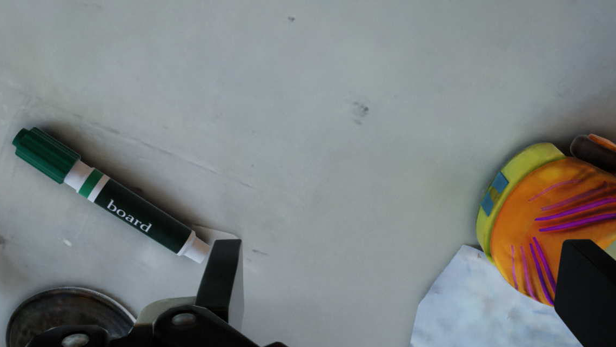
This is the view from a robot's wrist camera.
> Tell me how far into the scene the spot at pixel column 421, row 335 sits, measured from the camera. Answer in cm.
39.2 cm.
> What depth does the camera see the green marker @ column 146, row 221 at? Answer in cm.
34.9 cm.
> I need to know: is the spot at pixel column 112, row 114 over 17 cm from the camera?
Yes.
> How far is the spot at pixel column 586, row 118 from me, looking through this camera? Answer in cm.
33.6 cm.
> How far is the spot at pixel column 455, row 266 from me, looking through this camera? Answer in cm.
37.2 cm.
